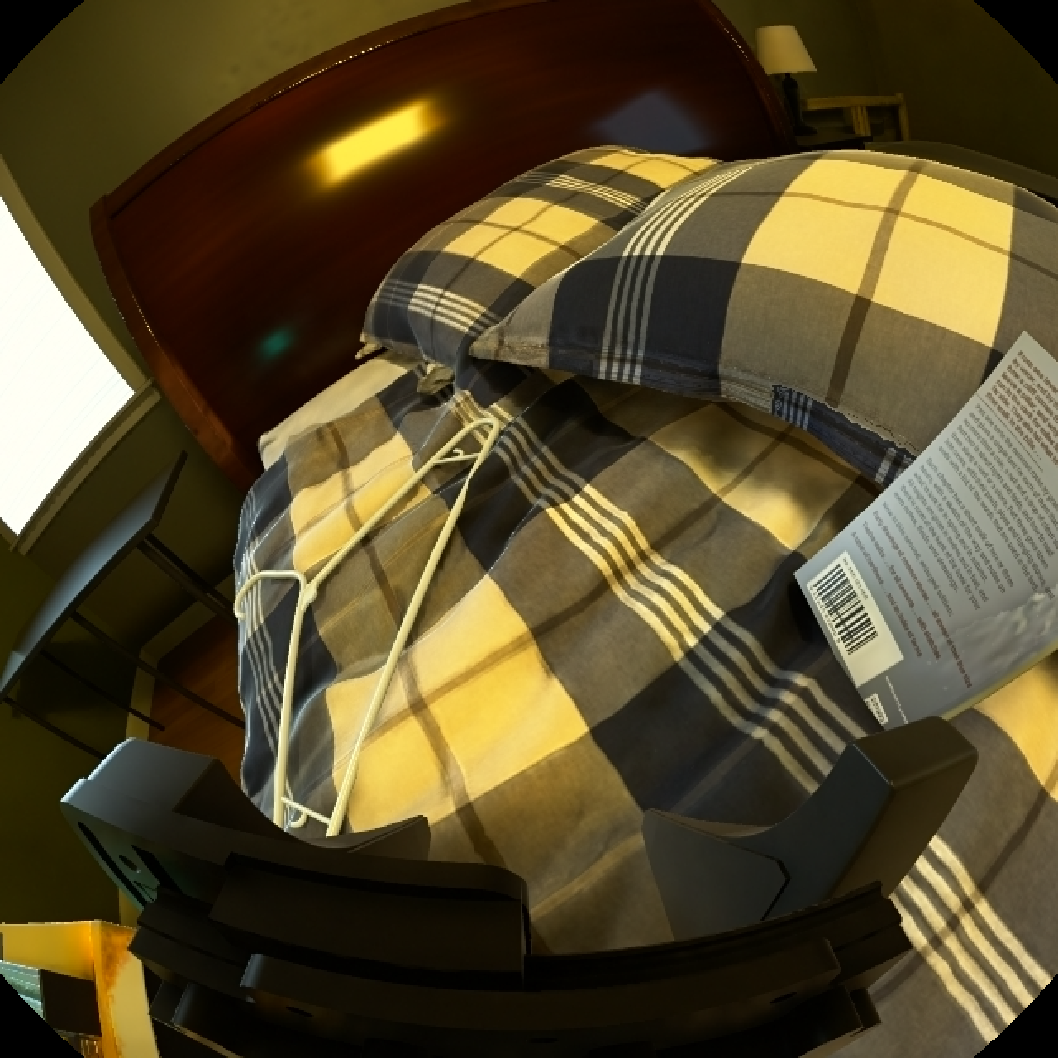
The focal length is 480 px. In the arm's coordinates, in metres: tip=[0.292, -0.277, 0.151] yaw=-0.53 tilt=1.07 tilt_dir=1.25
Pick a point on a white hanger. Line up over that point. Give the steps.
White hanger: pixel (379, 696)
Going straight down, the gripper lands at: (594, 841)
Error right in the image ≈ -0.121 m
Error up in the image ≈ 0.090 m
Image right, in the arm's axes = (cos(yaw), sin(yaw)) = (cos(-0.53), sin(-0.53)) = (0.863, -0.506)
Image up, in the arm's axes = (-sin(yaw), cos(yaw)) = (0.506, 0.863)
Move = error right × image right + error up × image up = -0.121 × (0.863, -0.506) + 0.090 × (0.506, 0.863) = (-0.059, 0.139) m
Target = tip + move = (0.292, -0.277) + (-0.059, 0.139) = (0.233, -0.138) m
Distance to move = √((-0.059)² + 0.139²) = 0.151 m
Already lined up (within 0.02 m)? 0.151 ≥ 0.02, so no
